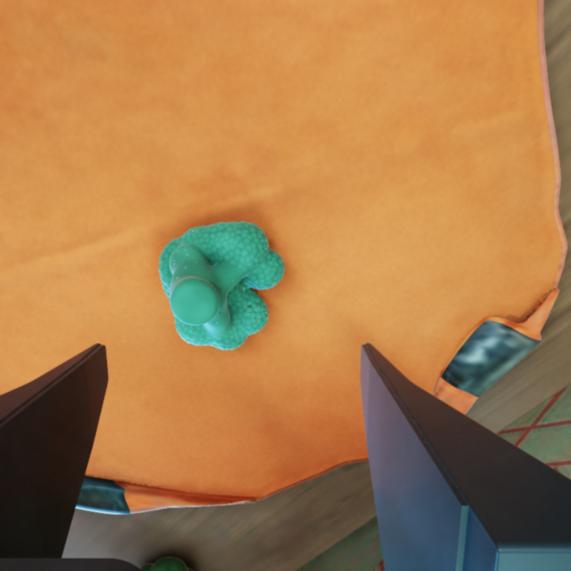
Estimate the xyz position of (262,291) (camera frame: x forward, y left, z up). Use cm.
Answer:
(21.2, 1.1, -0.3)

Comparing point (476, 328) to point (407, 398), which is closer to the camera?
point (407, 398)

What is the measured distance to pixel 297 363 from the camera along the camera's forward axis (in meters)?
0.231

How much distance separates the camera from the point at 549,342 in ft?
0.783

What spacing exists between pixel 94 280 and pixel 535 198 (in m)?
0.195

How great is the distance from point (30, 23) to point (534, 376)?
275 millimetres

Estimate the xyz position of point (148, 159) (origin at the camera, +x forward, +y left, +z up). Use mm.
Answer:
(183, 54, 49)

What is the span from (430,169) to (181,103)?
103mm

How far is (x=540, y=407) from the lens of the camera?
0.262 m

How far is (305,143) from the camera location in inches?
7.25

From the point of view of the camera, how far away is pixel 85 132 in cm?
17.6

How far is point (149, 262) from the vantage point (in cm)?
20.1

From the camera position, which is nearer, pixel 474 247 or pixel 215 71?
pixel 215 71

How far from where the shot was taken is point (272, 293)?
0.213 metres

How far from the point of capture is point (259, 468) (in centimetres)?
26.1

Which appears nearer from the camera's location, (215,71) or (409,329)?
(215,71)

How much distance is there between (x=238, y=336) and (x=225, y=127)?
0.083 meters
